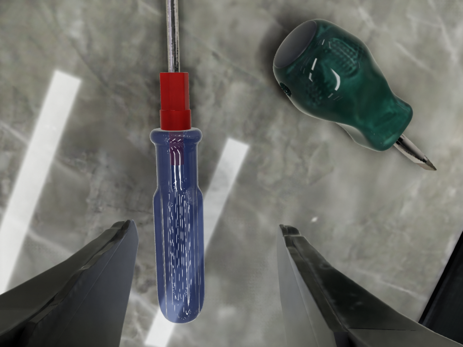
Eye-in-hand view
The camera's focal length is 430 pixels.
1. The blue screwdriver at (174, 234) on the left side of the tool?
Yep.
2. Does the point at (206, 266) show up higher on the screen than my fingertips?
Nope.
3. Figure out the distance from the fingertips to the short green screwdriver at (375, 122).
Around 8.4 centimeters.
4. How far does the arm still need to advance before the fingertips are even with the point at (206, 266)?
Around 1.5 centimeters.
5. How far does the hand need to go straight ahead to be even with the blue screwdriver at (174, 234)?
Around 1.2 centimeters.
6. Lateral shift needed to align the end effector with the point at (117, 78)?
Left: 3.7 centimeters.
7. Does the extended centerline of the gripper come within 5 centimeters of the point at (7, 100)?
Nope.
